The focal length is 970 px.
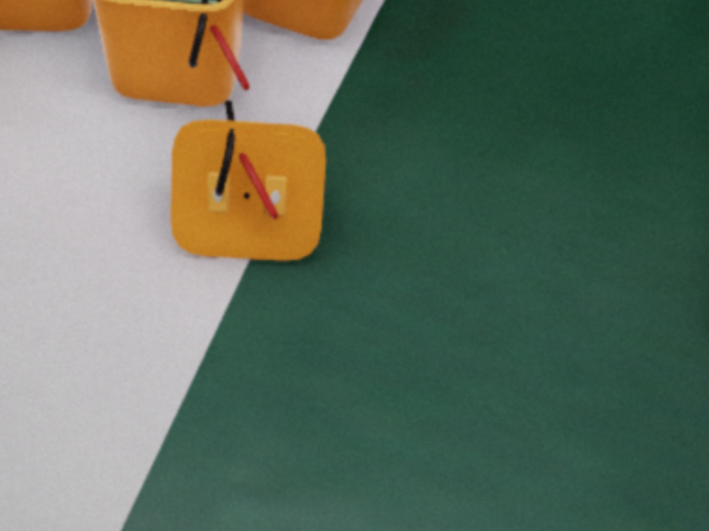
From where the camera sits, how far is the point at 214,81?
0.23 metres

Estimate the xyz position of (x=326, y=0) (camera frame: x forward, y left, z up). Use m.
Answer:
(0.244, 0.007, 0.067)

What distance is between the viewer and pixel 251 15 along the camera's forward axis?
10.18 inches

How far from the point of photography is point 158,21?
0.712 ft

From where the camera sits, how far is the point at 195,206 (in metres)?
0.21

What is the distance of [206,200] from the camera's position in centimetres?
21.3

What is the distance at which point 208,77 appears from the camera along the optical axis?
232mm

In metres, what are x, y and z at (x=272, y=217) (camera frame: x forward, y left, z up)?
(0.209, 0.018, 0.010)

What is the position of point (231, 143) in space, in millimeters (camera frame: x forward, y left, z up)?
(206, 27, 26)

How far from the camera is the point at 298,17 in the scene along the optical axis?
0.25 m

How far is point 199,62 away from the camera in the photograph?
22.7cm

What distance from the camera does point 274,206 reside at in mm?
208

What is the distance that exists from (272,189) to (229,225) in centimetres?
1.3
